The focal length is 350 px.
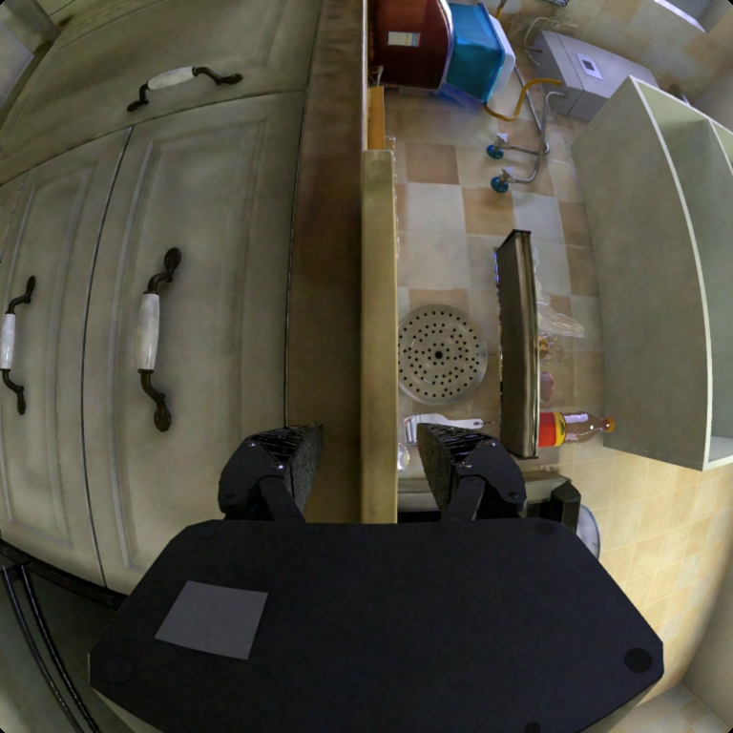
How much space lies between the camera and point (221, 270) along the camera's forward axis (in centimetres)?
25.7

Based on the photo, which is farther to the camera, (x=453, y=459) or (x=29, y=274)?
(x=29, y=274)

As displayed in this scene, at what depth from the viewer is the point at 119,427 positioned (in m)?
0.252

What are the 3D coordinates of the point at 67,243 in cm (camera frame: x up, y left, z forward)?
(12.9, 31.5, 26.4)

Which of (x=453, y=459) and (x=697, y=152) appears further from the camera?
(x=697, y=152)

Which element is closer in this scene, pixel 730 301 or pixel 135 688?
pixel 135 688

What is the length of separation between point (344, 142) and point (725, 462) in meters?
0.878

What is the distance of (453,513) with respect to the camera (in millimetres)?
90

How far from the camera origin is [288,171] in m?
0.263

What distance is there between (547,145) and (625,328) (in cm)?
59.5

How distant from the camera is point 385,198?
0.539ft

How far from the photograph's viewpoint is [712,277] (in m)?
0.643

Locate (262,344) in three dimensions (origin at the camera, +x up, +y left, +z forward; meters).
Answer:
(0.016, 0.076, 0.253)

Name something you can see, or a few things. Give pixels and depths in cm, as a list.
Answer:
- steel steamer plate [428, 359]: 79.9 cm
- cream cabinet panel [53, 311]: 25.8 cm
- long pale board [384, 246]: 16.2 cm
- wooden tray [374, 136]: 58.9 cm

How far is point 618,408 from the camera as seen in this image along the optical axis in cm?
75.6

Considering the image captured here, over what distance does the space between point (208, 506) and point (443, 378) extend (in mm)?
634

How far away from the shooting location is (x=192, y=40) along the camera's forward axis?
282 millimetres

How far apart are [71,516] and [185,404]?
0.638 ft
